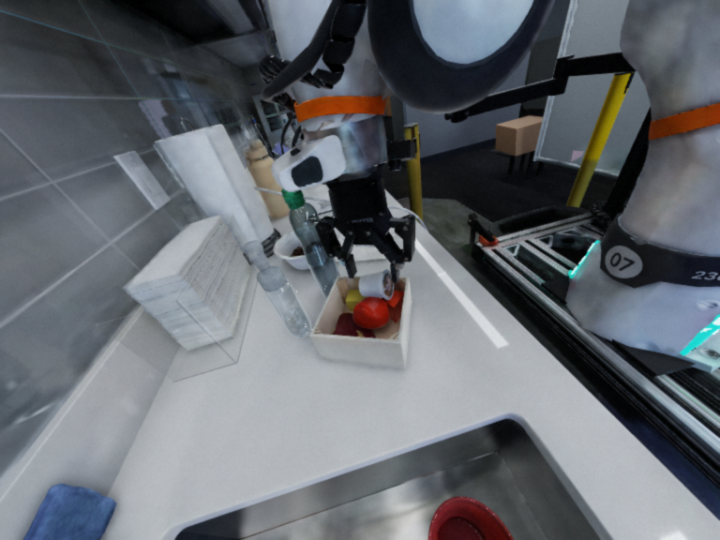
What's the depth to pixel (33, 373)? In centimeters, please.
26.4 centimeters
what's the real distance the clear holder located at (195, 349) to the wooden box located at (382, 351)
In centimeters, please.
29.1 centimeters
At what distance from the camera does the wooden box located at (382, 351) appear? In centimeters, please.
32.0 centimeters
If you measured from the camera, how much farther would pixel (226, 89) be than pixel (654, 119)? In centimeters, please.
112.4 centimeters
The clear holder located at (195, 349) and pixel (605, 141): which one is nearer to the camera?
the clear holder located at (195, 349)
